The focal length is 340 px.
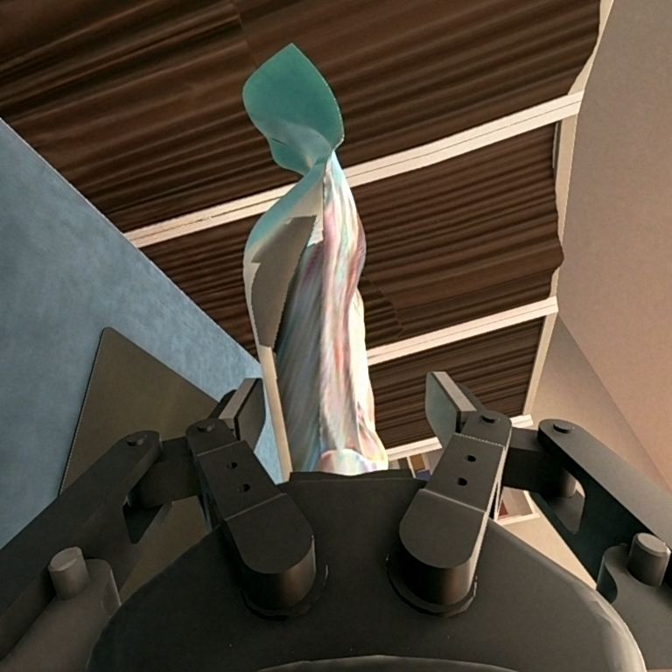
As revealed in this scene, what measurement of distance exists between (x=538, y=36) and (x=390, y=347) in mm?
681

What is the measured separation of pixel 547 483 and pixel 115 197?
0.87 m

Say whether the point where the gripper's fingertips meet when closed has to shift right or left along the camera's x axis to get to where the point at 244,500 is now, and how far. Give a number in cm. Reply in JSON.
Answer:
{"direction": "left", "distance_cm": 2.3}

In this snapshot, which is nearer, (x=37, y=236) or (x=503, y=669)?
(x=503, y=669)

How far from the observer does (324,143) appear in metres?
0.12

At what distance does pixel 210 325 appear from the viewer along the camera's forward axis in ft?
1.71

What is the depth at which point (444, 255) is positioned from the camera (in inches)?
31.34

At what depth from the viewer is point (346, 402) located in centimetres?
13.6

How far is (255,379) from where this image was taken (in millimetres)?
143

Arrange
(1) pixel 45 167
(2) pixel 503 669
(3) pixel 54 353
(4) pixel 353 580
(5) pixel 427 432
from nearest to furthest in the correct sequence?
(2) pixel 503 669 < (4) pixel 353 580 < (3) pixel 54 353 < (1) pixel 45 167 < (5) pixel 427 432

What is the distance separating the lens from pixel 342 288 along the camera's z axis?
0.404ft

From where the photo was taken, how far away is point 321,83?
8.1cm

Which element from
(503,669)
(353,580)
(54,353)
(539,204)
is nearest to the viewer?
(503,669)

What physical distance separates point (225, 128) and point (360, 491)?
0.69 metres

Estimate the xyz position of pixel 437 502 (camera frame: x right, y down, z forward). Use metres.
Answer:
(0.019, 0.031, 0.063)

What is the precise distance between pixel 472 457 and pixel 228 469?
5.7 cm

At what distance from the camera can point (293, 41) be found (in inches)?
19.78

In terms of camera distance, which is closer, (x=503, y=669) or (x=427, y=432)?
(x=503, y=669)

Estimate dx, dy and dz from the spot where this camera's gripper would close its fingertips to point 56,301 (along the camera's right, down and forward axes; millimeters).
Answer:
(-228, -53, 120)

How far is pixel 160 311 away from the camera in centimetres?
40.6

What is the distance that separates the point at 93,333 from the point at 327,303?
0.28 m

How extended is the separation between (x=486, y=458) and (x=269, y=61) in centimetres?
10.6

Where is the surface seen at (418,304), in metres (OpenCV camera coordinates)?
(0.207, -0.080, 0.851)

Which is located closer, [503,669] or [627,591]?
[503,669]

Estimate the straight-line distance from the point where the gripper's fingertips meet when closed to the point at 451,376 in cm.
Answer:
101.4

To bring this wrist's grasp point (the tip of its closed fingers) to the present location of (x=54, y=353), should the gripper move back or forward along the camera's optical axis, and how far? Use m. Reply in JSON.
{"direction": "forward", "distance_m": 0.106}

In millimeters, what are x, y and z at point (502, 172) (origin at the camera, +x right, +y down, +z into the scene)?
(352, -345, 720)
